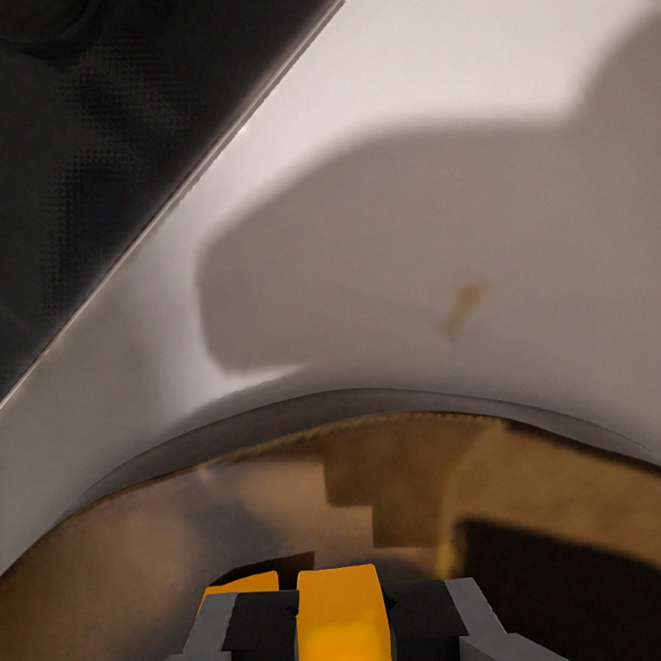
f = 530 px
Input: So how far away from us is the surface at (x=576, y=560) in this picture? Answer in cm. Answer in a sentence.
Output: The surface at (x=576, y=560) lies at roughly 12.2 centimetres from the camera.
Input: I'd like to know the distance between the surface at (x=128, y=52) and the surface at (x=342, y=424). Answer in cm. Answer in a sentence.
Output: In the real scene, the surface at (x=128, y=52) and the surface at (x=342, y=424) are separated by 11.1 centimetres, point to point.
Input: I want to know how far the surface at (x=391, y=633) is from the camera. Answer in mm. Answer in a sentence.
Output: From the viewpoint of this photo, the surface at (x=391, y=633) is 73 millimetres away.
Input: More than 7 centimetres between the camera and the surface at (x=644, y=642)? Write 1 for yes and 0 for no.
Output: 1
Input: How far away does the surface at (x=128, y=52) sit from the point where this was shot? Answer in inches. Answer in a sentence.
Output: Looking through the camera, the surface at (x=128, y=52) is about 5.4 inches away.
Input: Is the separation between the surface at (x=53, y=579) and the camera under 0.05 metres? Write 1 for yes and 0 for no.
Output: 0
